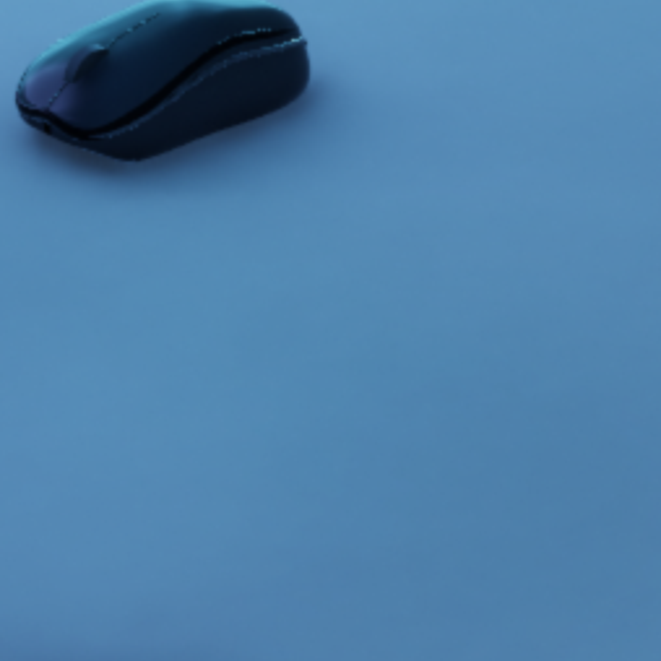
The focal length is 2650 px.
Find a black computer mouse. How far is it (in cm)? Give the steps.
Position in the image: (227, 61)
Endpoints: (26, 124), (296, 24)
Span in the image = √((296 - 26)² + (124 - 24)²) = 288 px
Actual span ≈ 9.6 cm
Distance from the camera = focal length · actual span / span in the image = 2650 · 9.6 / 288 = 88.3 cm
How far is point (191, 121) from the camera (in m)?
0.835
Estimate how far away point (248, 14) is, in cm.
85.1
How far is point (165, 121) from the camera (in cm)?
82.7
